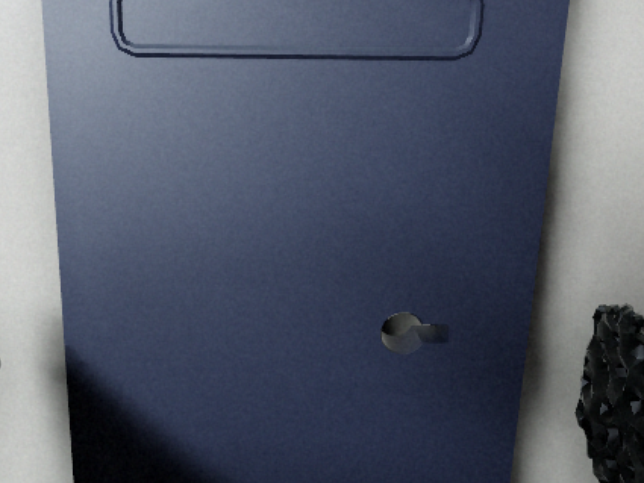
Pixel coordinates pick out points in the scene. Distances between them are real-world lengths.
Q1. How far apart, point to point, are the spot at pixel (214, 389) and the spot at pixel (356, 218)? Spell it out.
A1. Four centimetres

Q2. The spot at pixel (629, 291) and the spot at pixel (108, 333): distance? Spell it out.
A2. Nine centimetres

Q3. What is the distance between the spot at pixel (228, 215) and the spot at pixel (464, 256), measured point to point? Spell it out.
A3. Four centimetres

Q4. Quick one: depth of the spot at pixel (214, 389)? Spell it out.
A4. Ten centimetres

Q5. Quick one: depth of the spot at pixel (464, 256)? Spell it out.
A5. Ten centimetres

